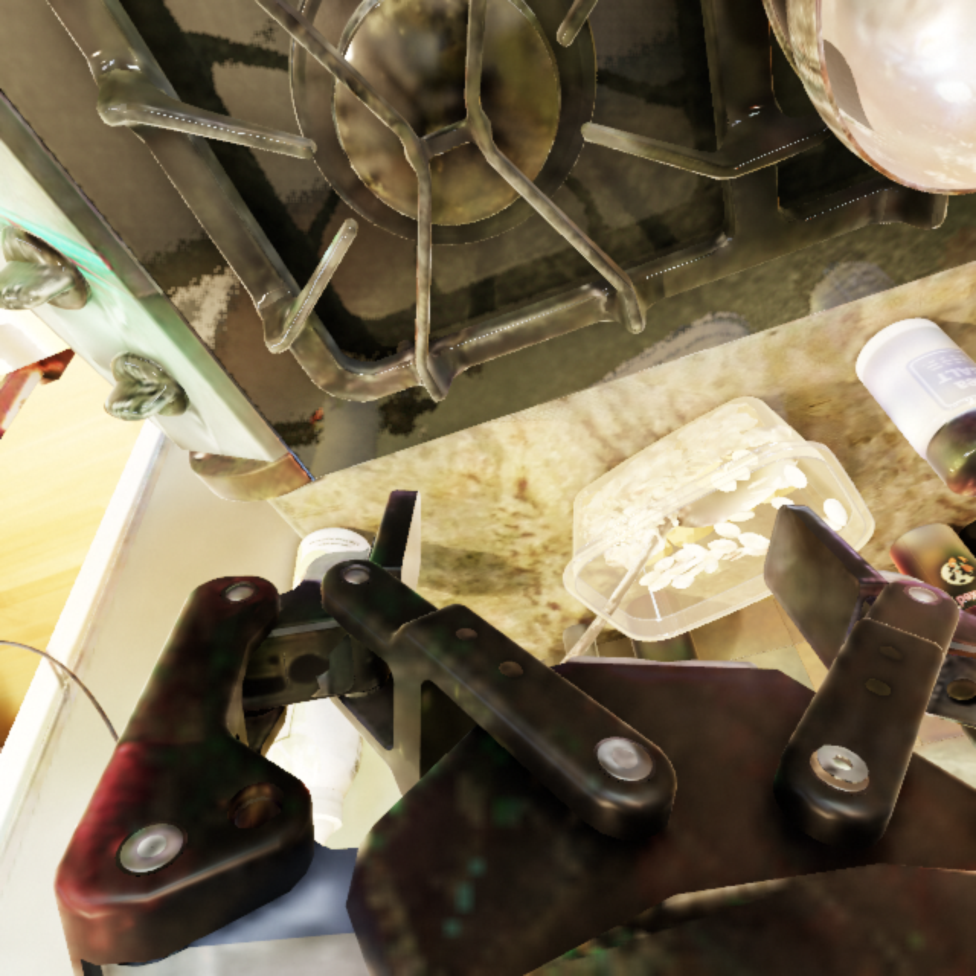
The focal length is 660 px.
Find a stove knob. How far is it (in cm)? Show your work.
Pixel: (134, 391)
Edges: (115, 384), (187, 395)
Size in pixels = sqrt((187 - 115)^2 + (395 - 384)^2) = 73 px
Actual size: about 4.4 cm
Distance from the camera = focal length * actual size / size in pixels = 660 * 4.4 / 73 = 39.8 cm
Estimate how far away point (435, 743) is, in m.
0.100
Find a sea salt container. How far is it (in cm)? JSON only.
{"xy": [909, 357], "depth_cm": 36.2}
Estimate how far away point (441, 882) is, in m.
0.067
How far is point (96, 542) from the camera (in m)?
1.017
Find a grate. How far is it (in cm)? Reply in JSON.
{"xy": [136, 87], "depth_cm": 23.3}
